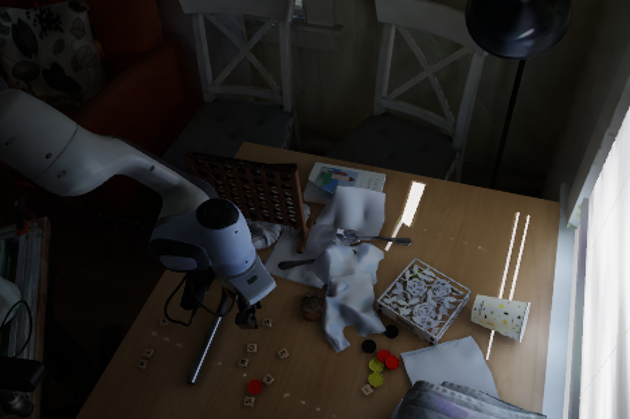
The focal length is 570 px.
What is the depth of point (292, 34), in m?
2.171
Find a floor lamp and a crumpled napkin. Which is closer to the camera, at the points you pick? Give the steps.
Floor lamp: at (512, 12), depth ≈ 106.5 cm
Crumpled napkin: at (355, 298), depth ≈ 128.5 cm
Comparison: 106.5 < 128.5
Answer: floor lamp
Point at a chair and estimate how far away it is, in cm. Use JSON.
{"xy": [253, 4], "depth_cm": 194.1}
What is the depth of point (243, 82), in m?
2.357
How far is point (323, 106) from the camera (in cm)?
243.8
